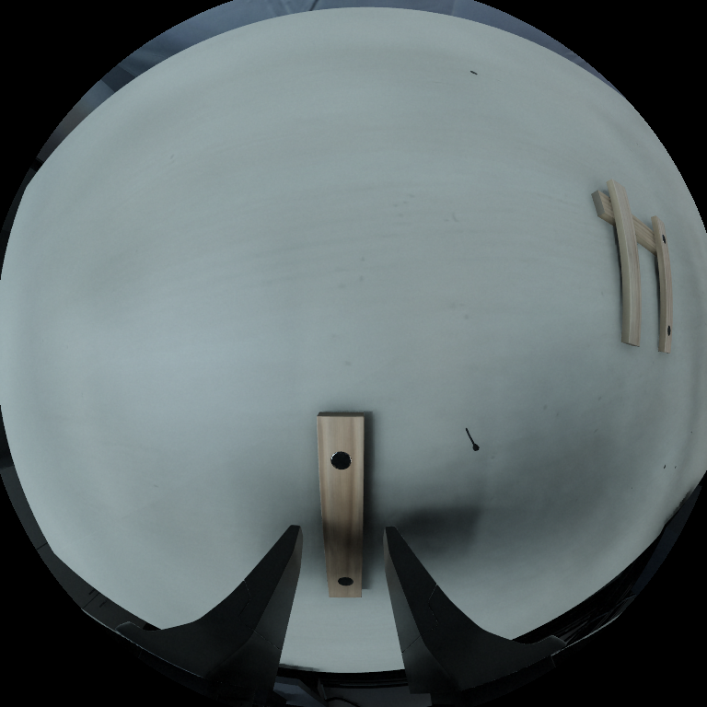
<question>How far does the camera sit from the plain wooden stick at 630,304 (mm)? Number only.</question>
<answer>86</answer>
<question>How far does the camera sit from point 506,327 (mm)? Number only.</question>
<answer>97</answer>
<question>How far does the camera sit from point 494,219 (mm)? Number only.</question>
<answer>96</answer>
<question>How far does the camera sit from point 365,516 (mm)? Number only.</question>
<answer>100</answer>
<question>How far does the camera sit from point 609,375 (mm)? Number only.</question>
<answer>96</answer>
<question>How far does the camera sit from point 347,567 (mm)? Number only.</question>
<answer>94</answer>
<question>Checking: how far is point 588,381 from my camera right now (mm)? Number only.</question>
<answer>97</answer>
